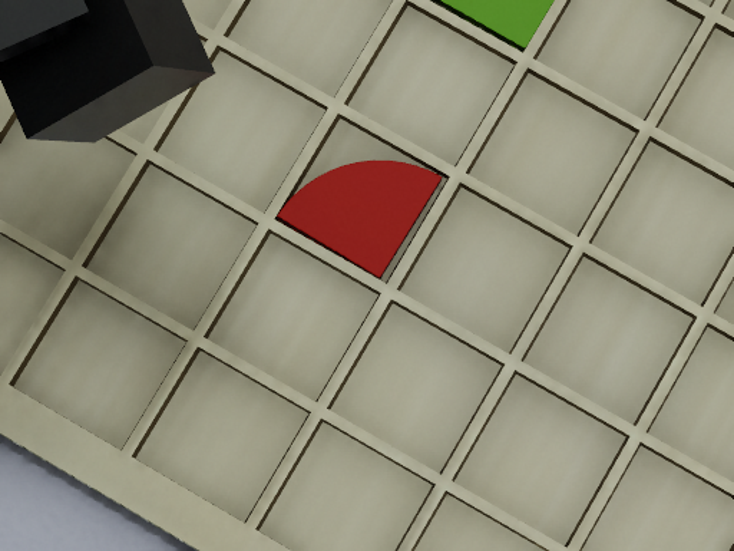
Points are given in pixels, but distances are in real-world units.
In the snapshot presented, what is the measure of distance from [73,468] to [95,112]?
0.13 meters

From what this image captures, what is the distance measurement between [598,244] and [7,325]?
12.2cm

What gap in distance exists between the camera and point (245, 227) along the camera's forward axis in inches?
19.48

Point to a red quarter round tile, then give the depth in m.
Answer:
[336, 201], 0.492 m

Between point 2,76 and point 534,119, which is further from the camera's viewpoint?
point 534,119

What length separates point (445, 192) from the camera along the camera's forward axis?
19.42 inches

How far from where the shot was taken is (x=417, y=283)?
1.616 ft

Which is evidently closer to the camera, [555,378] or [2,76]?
[2,76]

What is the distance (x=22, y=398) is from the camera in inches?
19.11

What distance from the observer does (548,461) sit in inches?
19.13

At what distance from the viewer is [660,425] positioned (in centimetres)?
48.7

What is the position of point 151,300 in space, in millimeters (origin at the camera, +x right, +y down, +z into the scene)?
(-44, 5, 492)

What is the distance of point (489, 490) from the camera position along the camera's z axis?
19.09 inches

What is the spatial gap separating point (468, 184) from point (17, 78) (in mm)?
147

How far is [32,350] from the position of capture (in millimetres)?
488

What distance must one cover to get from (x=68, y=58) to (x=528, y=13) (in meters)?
0.16

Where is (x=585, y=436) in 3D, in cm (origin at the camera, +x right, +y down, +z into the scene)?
(4.4, 3.3, 48.7)
